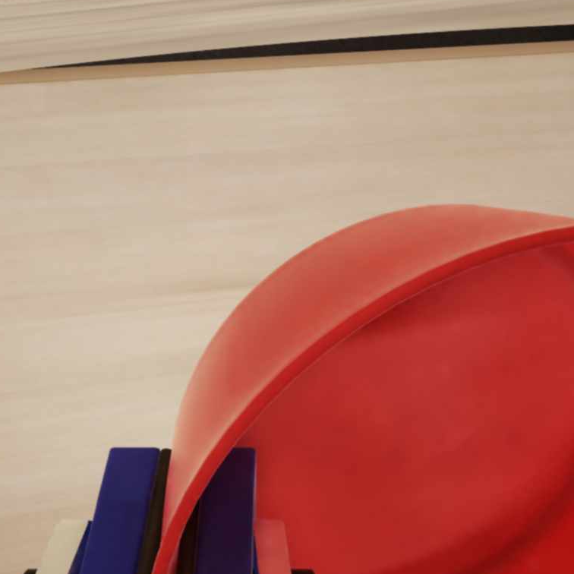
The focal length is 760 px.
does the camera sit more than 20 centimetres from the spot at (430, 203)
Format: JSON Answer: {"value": true}
